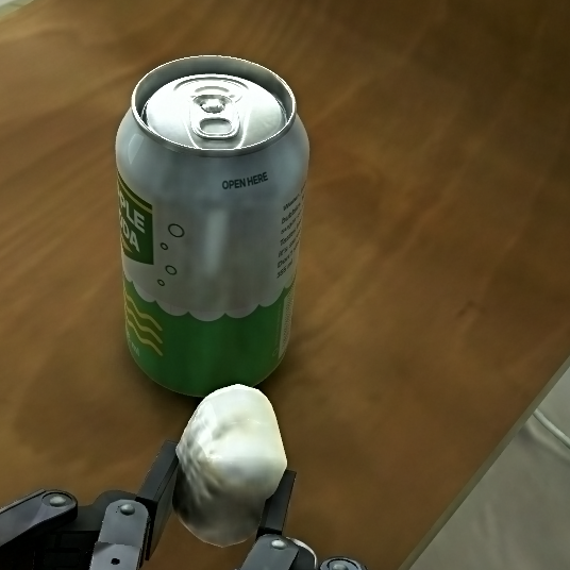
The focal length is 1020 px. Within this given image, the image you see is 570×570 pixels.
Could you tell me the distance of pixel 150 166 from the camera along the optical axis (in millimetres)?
325

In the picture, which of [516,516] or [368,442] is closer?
[368,442]

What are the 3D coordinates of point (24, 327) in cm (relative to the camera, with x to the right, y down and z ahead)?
(-10.7, 1.7, 41.9)

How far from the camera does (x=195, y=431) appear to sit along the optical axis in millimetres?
312

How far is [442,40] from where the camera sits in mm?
492

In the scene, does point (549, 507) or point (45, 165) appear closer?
point (45, 165)

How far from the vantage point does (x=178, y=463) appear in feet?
1.043

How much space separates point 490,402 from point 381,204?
12.2 cm

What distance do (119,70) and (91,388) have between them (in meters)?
0.203

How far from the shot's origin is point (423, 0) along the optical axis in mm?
489

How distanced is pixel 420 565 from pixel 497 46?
0.635 metres

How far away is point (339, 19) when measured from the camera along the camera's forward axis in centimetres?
51.8

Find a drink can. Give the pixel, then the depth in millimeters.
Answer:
(187, 115), 334 millimeters

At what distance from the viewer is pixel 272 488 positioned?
0.306 meters

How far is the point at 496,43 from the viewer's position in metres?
0.475

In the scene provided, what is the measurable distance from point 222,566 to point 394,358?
11.6cm

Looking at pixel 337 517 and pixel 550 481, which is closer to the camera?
pixel 337 517

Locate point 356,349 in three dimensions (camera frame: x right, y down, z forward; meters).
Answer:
(0.030, 0.027, 0.424)
